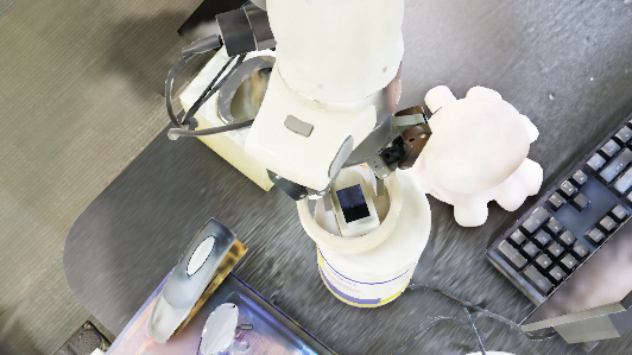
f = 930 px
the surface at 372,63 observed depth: 23.7 inches
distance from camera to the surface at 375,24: 22.2 inches
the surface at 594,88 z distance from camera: 44.3 inches
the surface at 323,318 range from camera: 41.5 inches
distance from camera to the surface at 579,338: 35.5 inches
